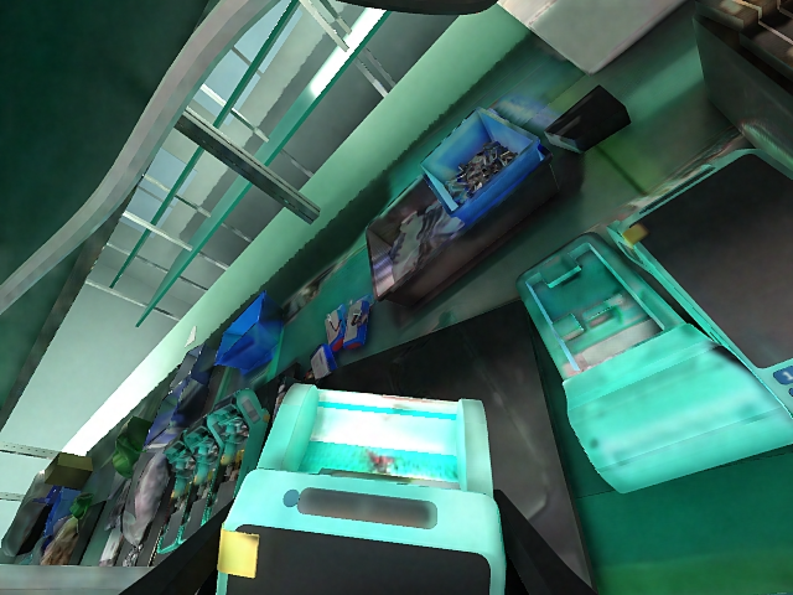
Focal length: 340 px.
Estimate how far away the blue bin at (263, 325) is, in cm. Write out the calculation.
Actual span: about 16.1 cm
Edge pixels: (224, 365), (279, 307)
Apparent span = sqrt((279 - 224)^2 + (365 - 307)^2) = 80 px
Distance = focal length * actual span / apparent span = 340 * 16.1 / 80 = 68.4 cm
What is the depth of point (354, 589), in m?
0.086
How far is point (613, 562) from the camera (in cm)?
18.8
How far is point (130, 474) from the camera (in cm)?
79.4
